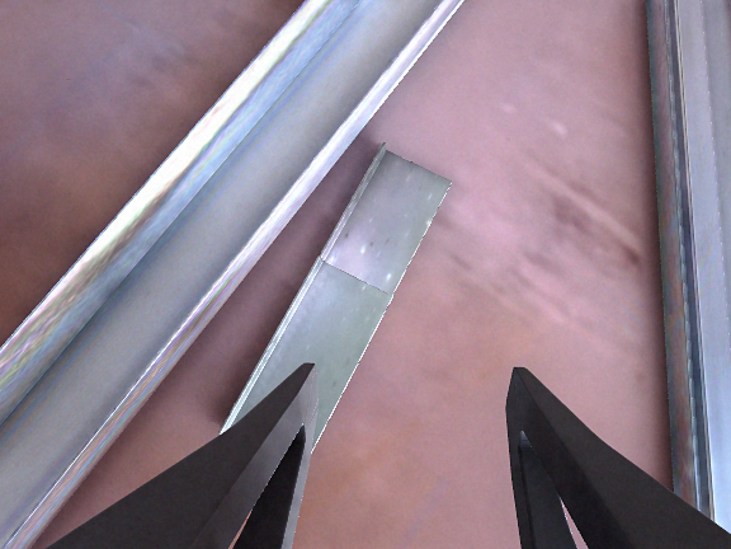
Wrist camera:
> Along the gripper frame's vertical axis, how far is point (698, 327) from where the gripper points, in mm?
The up/down move of the end effector in its own frame that lines it up with point (698, 327) is 32 mm down.
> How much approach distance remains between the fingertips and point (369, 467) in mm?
Point (369, 467) lies ahead of the gripper tips, along the gripper axis, by 28 mm.
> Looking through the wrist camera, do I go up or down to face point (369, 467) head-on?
Per the wrist feed, pointing the jaws at point (369, 467) needs a move down.
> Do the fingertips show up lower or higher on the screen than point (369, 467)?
In the camera image, the fingertips appear higher than point (369, 467).
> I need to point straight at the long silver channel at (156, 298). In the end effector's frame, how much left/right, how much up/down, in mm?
To line the gripper up with the long silver channel at (156, 298) in its own frame, it should move 104 mm left and 23 mm down.
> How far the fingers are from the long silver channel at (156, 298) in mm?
From the end effector fingertips to the long silver channel at (156, 298) it is 126 mm.
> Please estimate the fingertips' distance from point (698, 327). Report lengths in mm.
The distance separating point (698, 327) from the fingertips is 137 mm.
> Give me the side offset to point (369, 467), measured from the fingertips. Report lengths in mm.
To line the gripper up with point (369, 467), it needs to move 16 mm left.
